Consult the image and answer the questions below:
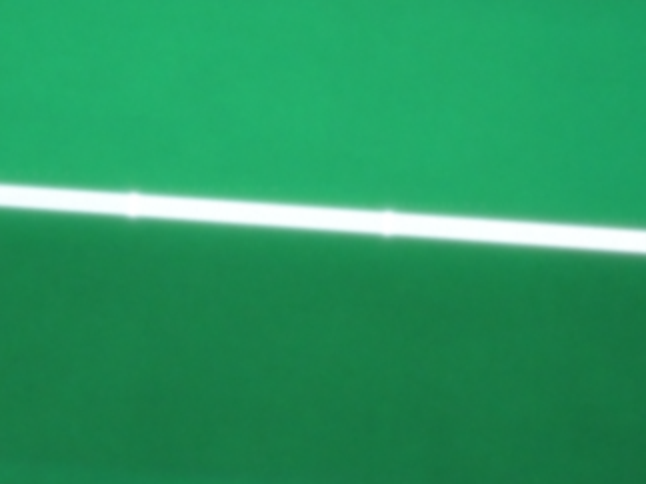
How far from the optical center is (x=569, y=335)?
29.5 centimetres

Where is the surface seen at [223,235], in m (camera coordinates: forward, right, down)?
(0.317, -0.032, -0.002)

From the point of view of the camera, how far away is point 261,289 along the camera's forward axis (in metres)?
0.307

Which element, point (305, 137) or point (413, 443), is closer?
point (413, 443)

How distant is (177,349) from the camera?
0.985 ft

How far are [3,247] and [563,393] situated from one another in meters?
0.185

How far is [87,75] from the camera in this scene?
34.7 cm

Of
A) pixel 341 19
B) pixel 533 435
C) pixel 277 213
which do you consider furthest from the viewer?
pixel 341 19

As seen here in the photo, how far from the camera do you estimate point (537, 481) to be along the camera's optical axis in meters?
0.275

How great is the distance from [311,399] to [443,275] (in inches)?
2.30

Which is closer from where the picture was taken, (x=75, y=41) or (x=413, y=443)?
(x=413, y=443)

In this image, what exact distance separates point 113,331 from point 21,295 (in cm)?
3.3

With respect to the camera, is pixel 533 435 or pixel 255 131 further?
pixel 255 131

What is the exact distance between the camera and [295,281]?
0.308 meters

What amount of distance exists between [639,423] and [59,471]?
174 millimetres

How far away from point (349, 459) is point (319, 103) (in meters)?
0.126

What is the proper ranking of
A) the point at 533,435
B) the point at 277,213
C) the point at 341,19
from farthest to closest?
the point at 341,19 > the point at 277,213 > the point at 533,435

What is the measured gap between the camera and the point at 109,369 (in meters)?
0.299

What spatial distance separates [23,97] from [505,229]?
0.173 metres

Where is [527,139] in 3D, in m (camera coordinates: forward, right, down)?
(0.326, 0.070, -0.035)

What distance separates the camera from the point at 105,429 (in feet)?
0.952

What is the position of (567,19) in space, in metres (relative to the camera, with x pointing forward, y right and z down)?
(0.347, 0.088, -0.081)

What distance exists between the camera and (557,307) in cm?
29.9
